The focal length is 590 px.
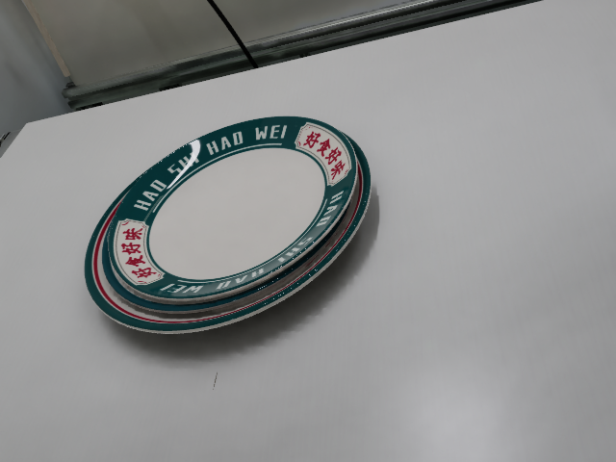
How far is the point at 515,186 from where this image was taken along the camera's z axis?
372 millimetres

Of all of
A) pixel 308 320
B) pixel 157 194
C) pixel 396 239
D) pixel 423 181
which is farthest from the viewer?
pixel 157 194

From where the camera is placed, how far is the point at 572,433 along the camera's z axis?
253mm

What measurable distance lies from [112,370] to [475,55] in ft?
1.244

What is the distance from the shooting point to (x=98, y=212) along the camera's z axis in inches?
19.30

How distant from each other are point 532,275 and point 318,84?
0.974 ft

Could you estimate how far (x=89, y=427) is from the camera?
0.330 m

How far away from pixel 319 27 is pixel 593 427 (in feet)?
2.136

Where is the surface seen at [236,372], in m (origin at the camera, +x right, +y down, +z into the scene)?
(-0.040, 0.079, 0.328)

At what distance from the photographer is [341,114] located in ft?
1.617

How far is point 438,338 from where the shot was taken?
30.7 cm

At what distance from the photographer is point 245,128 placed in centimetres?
46.3

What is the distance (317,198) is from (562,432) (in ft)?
0.663

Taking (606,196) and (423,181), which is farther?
(423,181)

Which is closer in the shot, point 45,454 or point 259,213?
point 45,454

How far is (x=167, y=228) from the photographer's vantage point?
1.376 feet

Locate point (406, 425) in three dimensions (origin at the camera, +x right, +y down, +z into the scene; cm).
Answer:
(4.7, 9.2, 27.7)
